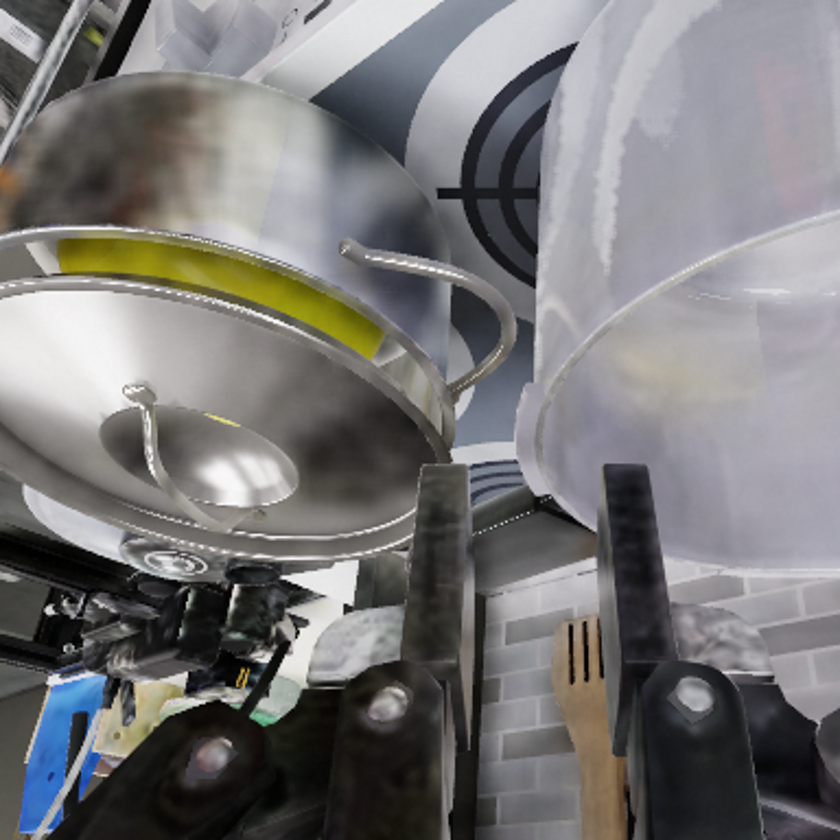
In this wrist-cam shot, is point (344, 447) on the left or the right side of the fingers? left
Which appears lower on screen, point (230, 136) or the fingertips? the fingertips
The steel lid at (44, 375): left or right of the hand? left
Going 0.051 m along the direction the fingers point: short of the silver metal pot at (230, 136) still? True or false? true
